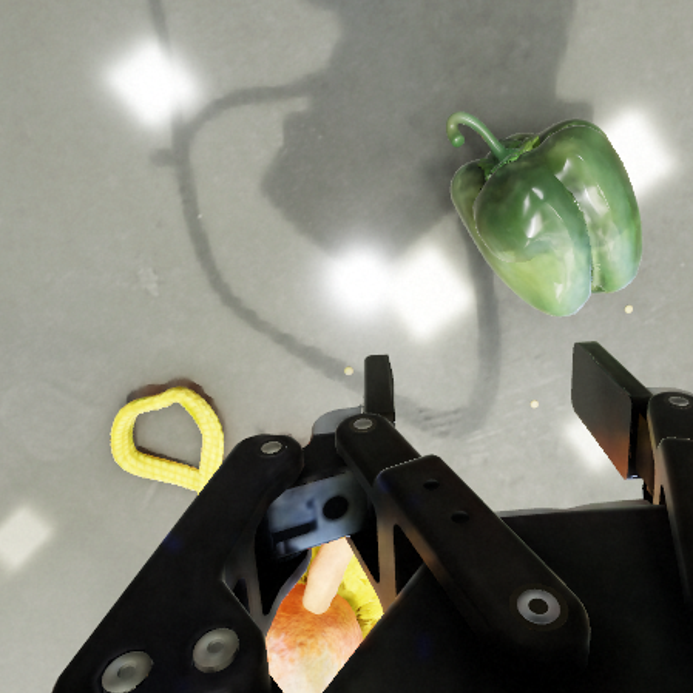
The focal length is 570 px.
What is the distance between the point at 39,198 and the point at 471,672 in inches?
12.51

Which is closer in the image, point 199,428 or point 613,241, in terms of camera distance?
point 613,241

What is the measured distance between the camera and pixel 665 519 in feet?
0.300

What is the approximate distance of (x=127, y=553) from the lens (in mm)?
384

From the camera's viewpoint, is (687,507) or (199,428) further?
(199,428)

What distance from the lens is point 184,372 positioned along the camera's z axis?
0.342 metres

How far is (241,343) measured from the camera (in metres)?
0.335

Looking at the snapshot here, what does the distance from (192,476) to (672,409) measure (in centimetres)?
29.3

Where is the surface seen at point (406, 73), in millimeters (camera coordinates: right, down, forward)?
(32, -144, 280)

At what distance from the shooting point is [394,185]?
300 mm

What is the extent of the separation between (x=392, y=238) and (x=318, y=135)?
0.068 m

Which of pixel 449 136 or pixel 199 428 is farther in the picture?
pixel 199 428

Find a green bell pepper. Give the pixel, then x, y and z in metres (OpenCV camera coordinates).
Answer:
[534, 232], at (0.080, -0.049, 0.230)

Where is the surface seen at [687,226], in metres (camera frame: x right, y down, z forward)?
(0.196, -0.069, 0.301)

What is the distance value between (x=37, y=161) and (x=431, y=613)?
0.310 meters

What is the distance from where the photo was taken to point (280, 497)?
115 millimetres

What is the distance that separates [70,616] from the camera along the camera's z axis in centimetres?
40.1

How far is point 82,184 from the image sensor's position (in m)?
0.307
